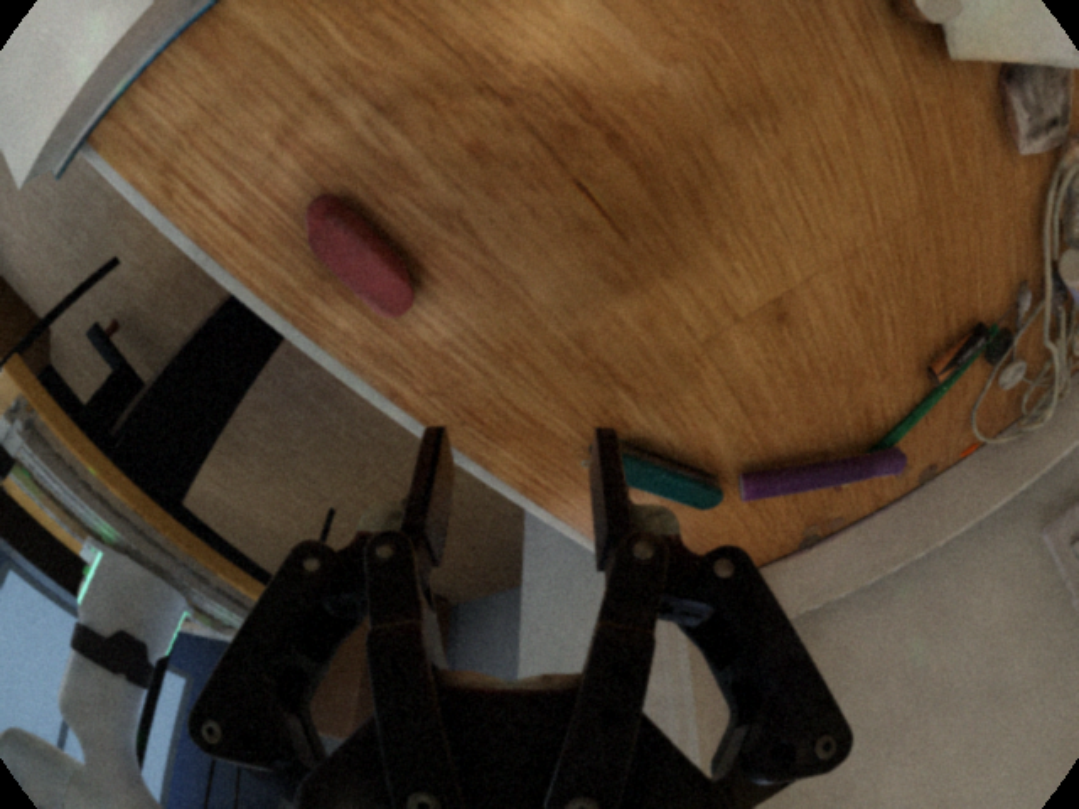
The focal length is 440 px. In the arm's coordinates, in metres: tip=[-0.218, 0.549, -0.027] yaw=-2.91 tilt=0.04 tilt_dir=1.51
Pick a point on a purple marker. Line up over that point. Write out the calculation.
Purple marker: pixel (847, 472)
Where the gripper would land: (527, 327)
Gap right in the image ~ 0.194 m
Gap up in the image ~ -0.080 m
Image right, in the arm's axes = (cos(yaw), sin(yaw)) = (cos(-2.91), sin(-2.91)) = (-0.973, -0.230)
Image up, in the arm's axes = (-sin(yaw), cos(yaw)) = (0.230, -0.973)
Move = gap right * image right + gap up * image up = 0.194 * (-0.973, -0.230) + (-0.080) * (0.230, -0.973) = (-0.207, 0.033) m
Goal = tip + move = (-0.218, 0.549) + (-0.207, 0.033) = (-0.425, 0.582) m
Distance to move = sqrt((-0.207)**2 + 0.033**2) = 0.210 m
Lined up to begin with (within 0.02 m)? 0.210 >= 0.02, so no
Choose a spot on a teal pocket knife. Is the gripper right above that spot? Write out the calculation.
Teal pocket knife: pixel (688, 477)
Where the gripper would land: (527, 327)
Gap right in the image ~ 0.088 m
Gap up in the image ~ -0.088 m
Image right, in the arm's axes = (cos(yaw), sin(yaw)) = (cos(-2.91), sin(-2.91)) = (-0.973, -0.230)
Image up, in the arm's axes = (-sin(yaw), cos(yaw)) = (0.230, -0.973)
Move = gap right * image right + gap up * image up = 0.088 * (-0.973, -0.230) + (-0.088) * (0.230, -0.973) = (-0.106, 0.065) m
Goal = tip + move = (-0.218, 0.549) + (-0.106, 0.065) = (-0.324, 0.614) m
Distance to move = sqrt((-0.106)**2 + 0.065**2) = 0.124 m
Lined up (within 0.02 m)? 0.124 >= 0.02, so no
